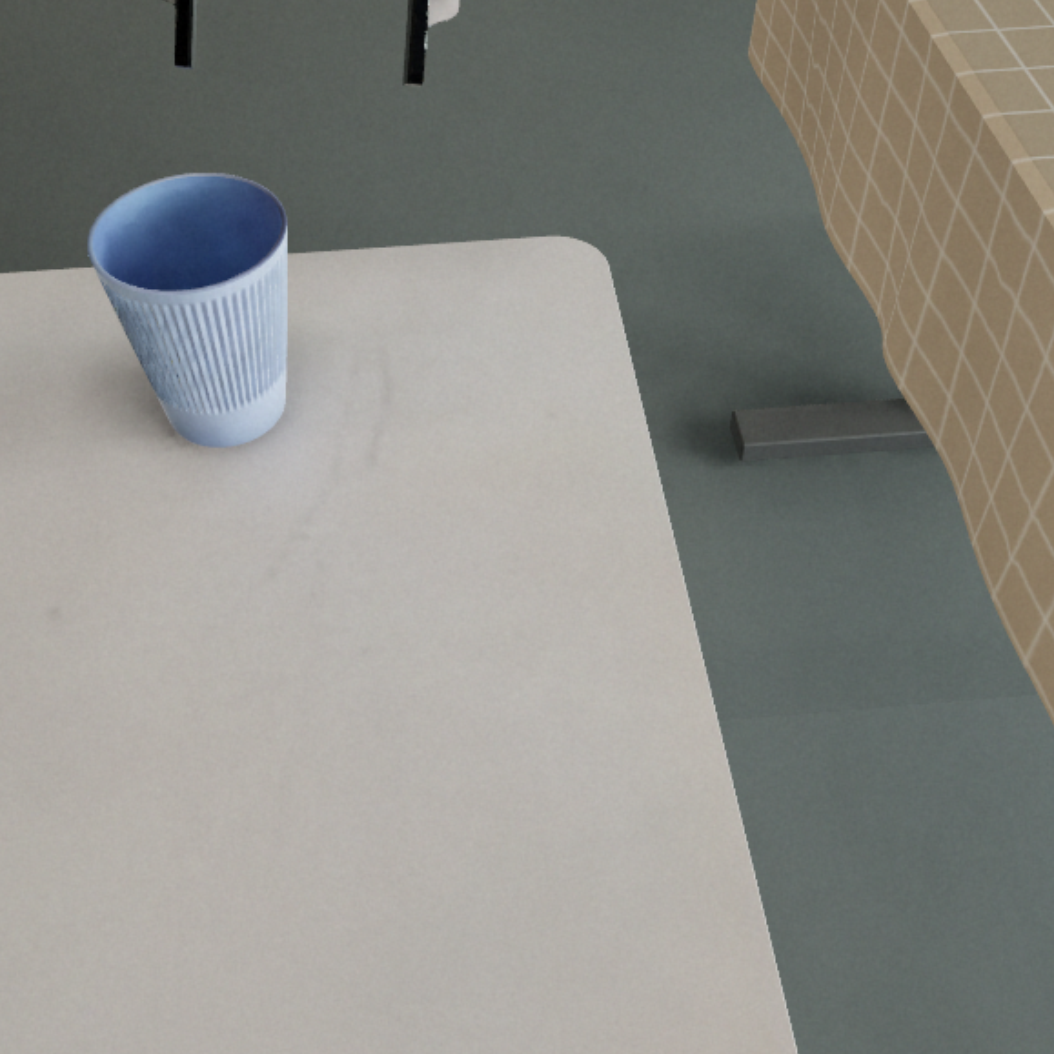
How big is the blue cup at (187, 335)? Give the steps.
Actual size ≈ 12.0 cm
Edge pixels: (187, 172), (187, 440)
Size in pixels = 440 − 172 = 268 px
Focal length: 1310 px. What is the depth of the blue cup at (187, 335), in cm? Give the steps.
Distance = focal length × actual size / size in pixels = 1310 × 12.0 / 268 = 58.7 cm
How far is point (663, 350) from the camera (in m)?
1.732
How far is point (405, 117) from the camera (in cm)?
213.9
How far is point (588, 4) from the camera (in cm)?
238.6
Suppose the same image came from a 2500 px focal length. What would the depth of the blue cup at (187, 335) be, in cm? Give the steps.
Distance = focal length × actual size / size in pixels = 2500 × 12.0 / 268 = 111.9 cm
